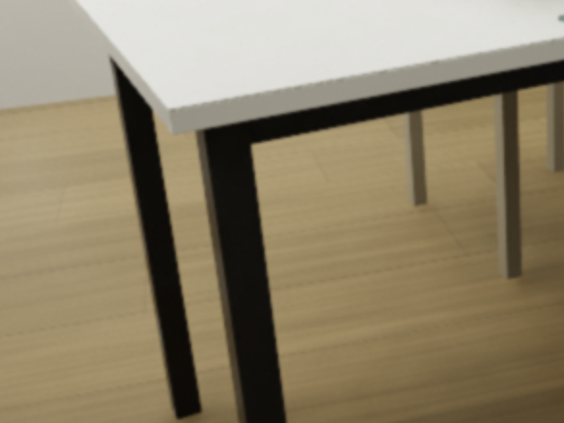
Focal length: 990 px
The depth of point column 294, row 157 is 9.4 ft.
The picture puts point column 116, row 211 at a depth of 8.7 ft.
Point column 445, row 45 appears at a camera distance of 3.3 ft.
